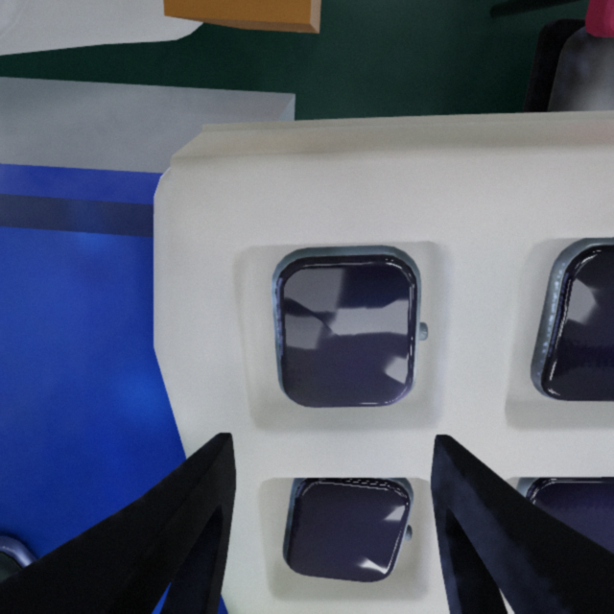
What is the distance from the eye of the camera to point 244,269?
145 millimetres

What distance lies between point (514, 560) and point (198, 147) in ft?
0.371

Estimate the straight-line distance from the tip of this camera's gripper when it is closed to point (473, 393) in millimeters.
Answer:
54

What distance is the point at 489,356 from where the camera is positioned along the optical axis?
0.471 ft

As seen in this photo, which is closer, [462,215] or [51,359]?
[462,215]

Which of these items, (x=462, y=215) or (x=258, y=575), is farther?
(x=258, y=575)

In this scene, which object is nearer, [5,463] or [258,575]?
[258,575]

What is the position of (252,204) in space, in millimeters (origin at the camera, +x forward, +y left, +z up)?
(128, 13, 25)

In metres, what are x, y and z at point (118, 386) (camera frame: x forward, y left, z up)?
(0.208, 0.074, -0.031)

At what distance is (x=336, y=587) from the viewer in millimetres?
192

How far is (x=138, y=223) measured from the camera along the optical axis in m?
0.192

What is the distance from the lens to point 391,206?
0.127m

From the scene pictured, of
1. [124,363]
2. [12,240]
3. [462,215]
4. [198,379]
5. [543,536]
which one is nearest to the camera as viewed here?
[543,536]

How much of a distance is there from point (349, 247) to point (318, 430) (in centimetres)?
5.6

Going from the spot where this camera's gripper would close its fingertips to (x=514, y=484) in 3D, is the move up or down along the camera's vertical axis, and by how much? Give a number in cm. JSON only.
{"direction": "down", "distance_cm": 2.7}

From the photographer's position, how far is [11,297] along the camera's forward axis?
192 millimetres

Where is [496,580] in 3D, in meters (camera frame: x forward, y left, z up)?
(0.074, -0.026, -0.038)

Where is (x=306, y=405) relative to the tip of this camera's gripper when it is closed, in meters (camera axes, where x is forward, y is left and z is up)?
(0.041, 0.006, 0.004)

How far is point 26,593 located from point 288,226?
92mm

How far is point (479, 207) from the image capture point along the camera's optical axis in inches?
4.98

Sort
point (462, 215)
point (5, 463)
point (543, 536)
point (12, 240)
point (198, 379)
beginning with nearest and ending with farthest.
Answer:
point (543, 536), point (462, 215), point (198, 379), point (12, 240), point (5, 463)

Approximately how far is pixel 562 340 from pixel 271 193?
8.7 centimetres

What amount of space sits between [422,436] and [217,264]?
7.8cm

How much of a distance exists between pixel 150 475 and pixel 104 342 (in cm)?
6.6

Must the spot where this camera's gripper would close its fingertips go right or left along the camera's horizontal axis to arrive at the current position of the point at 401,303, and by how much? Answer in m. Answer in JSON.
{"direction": "right", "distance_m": 0.019}

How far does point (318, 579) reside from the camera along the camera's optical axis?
0.195m

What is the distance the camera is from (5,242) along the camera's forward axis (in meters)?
0.182
